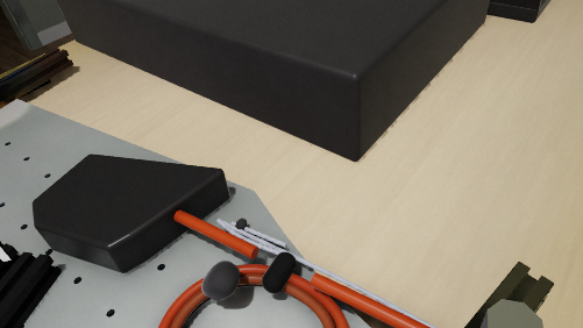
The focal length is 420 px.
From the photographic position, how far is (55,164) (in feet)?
1.253

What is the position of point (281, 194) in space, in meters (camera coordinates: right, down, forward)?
(-0.009, 0.024, 0.344)

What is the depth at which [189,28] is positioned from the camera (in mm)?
393

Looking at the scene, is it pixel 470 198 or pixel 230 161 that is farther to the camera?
pixel 230 161

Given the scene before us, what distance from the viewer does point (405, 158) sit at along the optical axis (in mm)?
359

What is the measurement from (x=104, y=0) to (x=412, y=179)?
1.256 feet

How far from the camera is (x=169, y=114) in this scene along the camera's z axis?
1.446 feet

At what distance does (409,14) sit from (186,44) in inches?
8.32

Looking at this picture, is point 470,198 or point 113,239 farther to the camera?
point 470,198

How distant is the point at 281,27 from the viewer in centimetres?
36.7

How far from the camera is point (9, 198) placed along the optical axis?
0.356m

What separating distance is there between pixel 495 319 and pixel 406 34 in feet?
0.941

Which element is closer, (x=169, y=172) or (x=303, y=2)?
(x=169, y=172)

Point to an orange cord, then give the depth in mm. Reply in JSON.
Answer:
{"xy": [308, 292], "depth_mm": 252}

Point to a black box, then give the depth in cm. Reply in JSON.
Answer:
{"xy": [134, 212], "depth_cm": 28.7}

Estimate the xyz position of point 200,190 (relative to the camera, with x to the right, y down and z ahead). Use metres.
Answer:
(-0.064, 0.018, 0.299)

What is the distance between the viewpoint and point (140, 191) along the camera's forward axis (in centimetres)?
30.0

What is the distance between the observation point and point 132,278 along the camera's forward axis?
0.943ft

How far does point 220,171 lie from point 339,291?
12.4 cm
